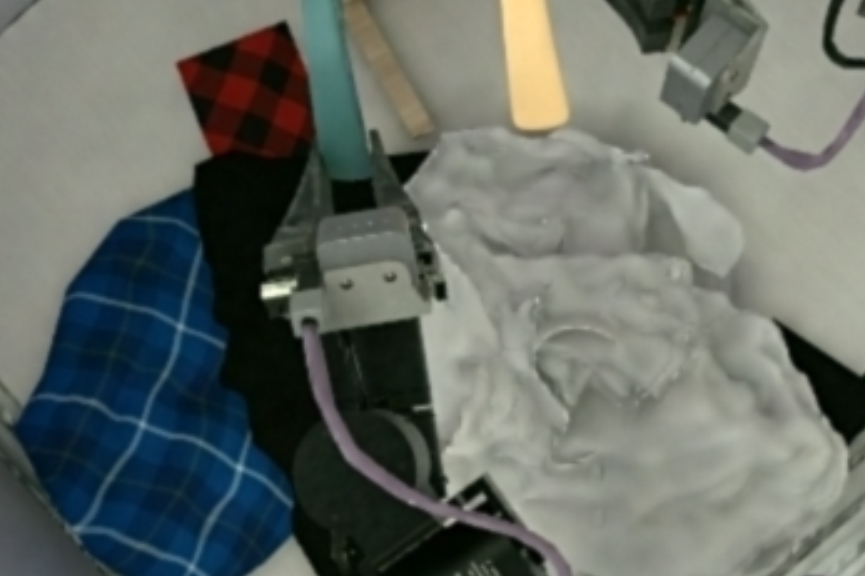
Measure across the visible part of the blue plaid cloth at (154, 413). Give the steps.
Actual size ≈ 18.4 cm
Opposite edges: (27, 456), (228, 389)
Size in the image = √((228 - 27)² + (456 - 389)²) = 212 px
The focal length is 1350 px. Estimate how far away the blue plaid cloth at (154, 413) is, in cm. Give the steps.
Depth = focal length · actual size / size in the image = 1350 · 18.4 / 212 = 117.2 cm
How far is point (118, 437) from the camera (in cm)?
112.8
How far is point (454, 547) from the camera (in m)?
0.676
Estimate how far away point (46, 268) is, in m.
1.167
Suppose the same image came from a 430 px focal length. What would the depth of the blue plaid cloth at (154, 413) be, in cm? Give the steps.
Depth = focal length · actual size / size in the image = 430 · 18.4 / 212 = 37.3 cm
